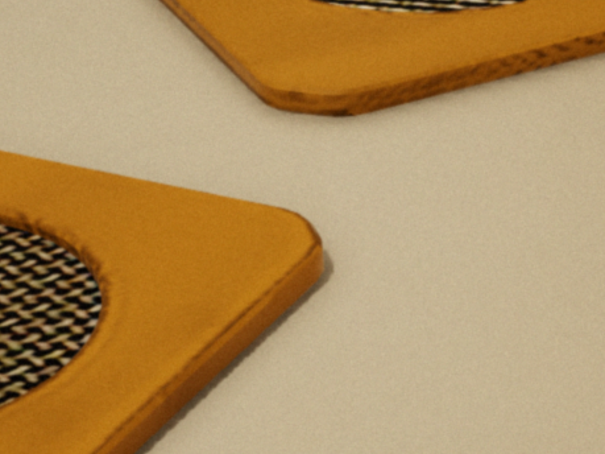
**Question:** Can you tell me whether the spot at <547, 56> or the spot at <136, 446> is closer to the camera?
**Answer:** The spot at <136, 446>.

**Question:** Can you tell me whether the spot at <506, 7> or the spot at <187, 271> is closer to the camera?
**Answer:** The spot at <187, 271>.

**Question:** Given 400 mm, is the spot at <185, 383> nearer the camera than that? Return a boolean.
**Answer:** False

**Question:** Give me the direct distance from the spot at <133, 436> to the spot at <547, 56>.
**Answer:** 181 mm.

